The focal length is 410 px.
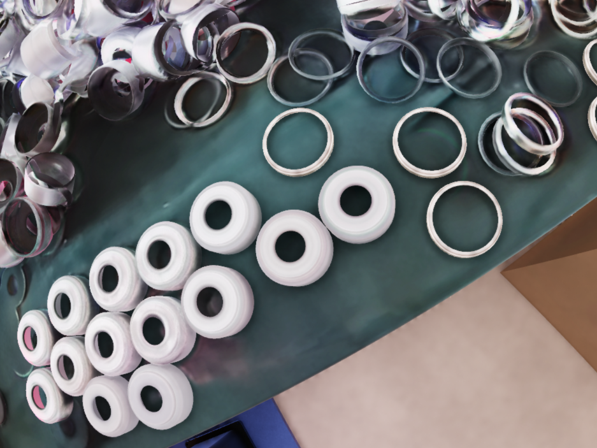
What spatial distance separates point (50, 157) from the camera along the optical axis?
44.8 cm

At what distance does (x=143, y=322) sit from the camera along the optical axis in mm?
380

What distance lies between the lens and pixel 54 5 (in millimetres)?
394

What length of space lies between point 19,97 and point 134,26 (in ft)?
0.630

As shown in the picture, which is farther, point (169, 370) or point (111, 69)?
point (111, 69)

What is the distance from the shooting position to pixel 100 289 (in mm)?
397

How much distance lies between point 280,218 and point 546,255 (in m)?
0.585

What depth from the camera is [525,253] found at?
3.099 feet

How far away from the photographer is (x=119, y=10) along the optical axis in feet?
1.222

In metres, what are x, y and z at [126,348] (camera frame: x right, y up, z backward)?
(-0.178, -0.125, -0.383)

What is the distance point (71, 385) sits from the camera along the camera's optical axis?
0.389 metres

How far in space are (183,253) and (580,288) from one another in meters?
0.626

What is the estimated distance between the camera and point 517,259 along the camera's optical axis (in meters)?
0.951

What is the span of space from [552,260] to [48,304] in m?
0.748

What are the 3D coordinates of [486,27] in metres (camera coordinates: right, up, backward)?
(0.189, 0.206, -0.361)

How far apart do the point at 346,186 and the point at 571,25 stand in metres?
0.322

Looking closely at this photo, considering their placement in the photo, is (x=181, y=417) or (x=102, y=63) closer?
(x=181, y=417)

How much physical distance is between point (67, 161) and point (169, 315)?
24.6 cm

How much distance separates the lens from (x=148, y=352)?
37.3 cm

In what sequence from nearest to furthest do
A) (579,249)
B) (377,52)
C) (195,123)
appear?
(377,52) → (195,123) → (579,249)

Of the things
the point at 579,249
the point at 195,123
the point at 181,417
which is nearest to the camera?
the point at 181,417

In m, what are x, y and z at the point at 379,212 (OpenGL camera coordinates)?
(0.069, 0.010, -0.345)
